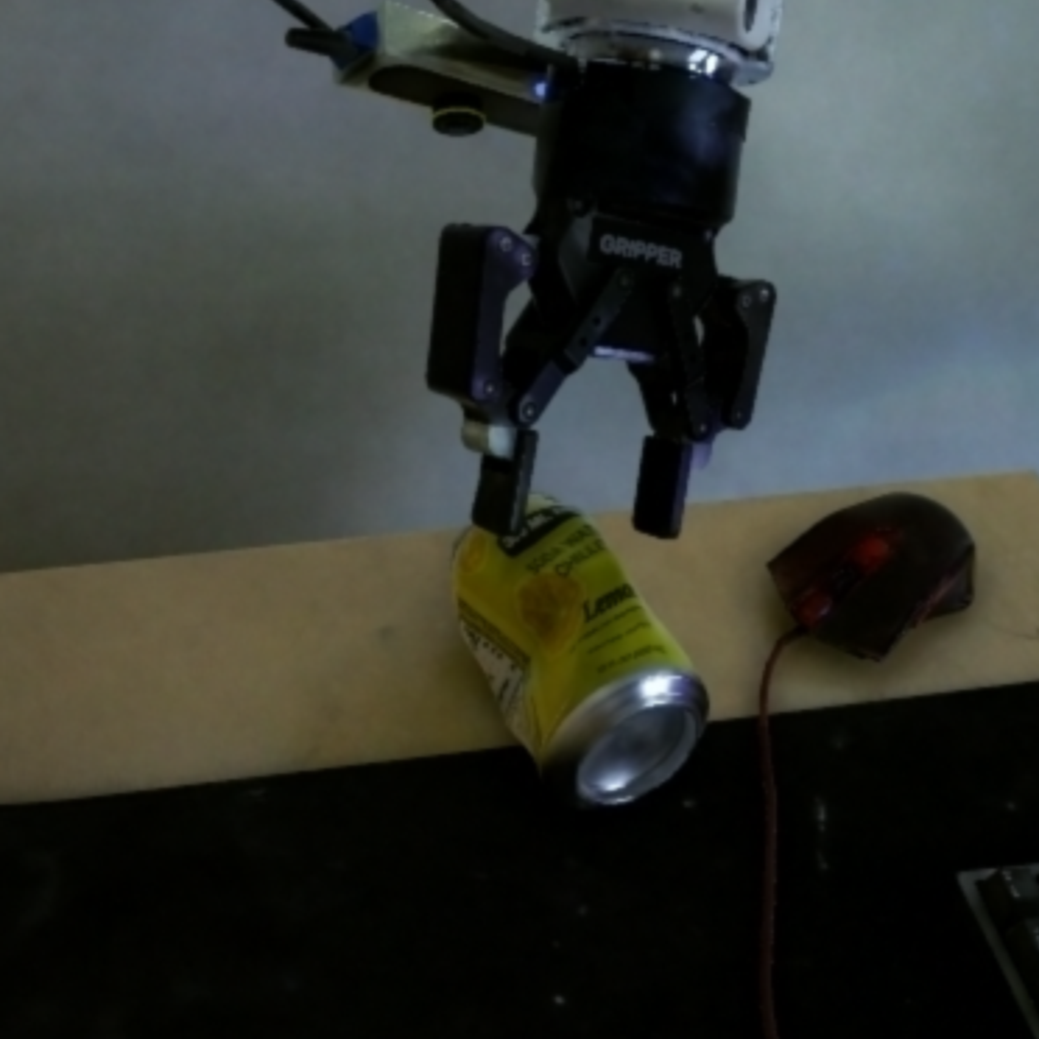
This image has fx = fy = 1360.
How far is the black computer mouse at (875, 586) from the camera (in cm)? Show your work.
True size ≈ 6.6 cm
Endpoints: (830, 514), (906, 633)
Apparent size = sqrt((906 - 830)^2 + (633 - 514)^2) = 141 px
Depth = focal length * true size / apparent size = 1360 * 6.6 / 141 = 63.7 cm
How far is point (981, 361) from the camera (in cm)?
117.6
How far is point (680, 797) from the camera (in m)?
0.51
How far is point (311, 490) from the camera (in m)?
1.00
